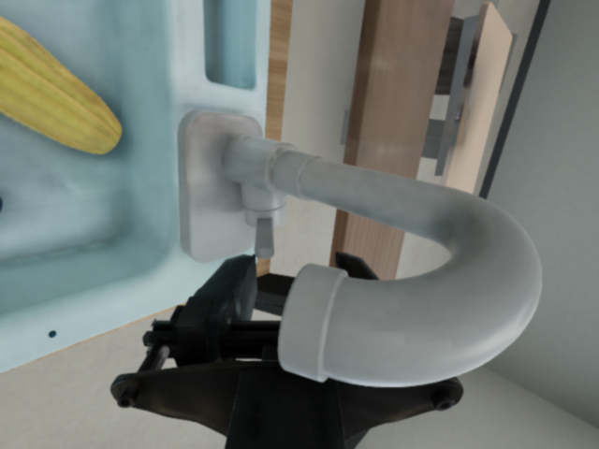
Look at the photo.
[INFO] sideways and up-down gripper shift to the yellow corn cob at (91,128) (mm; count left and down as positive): (103, -66)
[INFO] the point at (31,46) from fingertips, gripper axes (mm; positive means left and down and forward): (113, -101, 23)
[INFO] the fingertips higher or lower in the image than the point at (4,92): lower
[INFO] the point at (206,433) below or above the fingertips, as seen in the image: below
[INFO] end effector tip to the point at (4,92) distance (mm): 147
